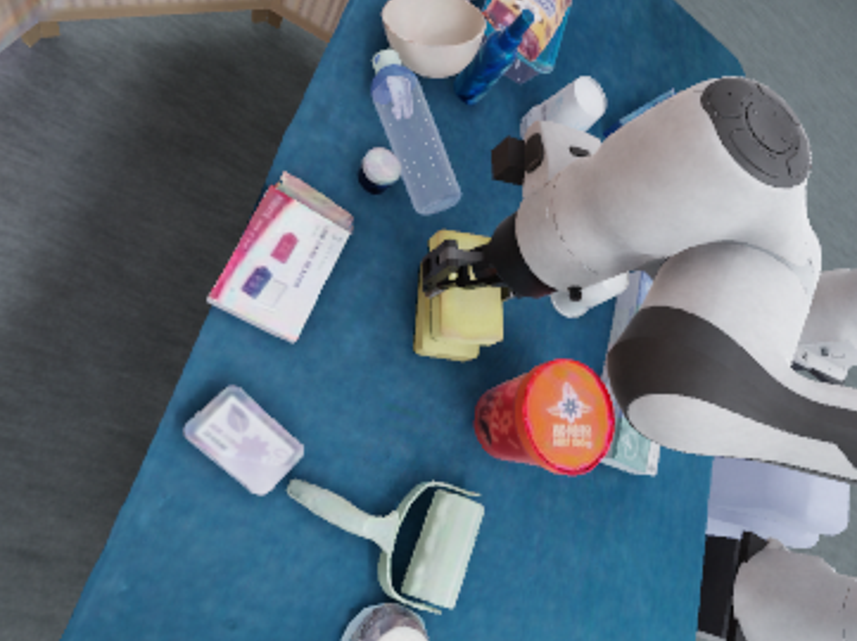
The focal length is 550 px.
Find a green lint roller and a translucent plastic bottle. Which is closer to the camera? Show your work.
Green lint roller: at (452, 540), depth ≈ 54.3 cm
Translucent plastic bottle: at (423, 160), depth ≈ 60.4 cm
Depths: 54.3 < 60.4
Closer: green lint roller
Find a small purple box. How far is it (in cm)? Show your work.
Position in the image: (229, 442)
Endpoints: (204, 406), (284, 476)
Span in pixels = √((284 − 204)² + (476 − 406)²) = 106 px
Real span ≈ 9.2 cm
Depth = focal length × real span ÷ span in pixels = 550 × 9.2 ÷ 106 = 47.7 cm
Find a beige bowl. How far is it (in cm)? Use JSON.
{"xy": [411, 24], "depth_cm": 68.1}
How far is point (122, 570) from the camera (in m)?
0.45
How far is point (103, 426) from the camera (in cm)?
108.2
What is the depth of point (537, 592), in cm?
63.9
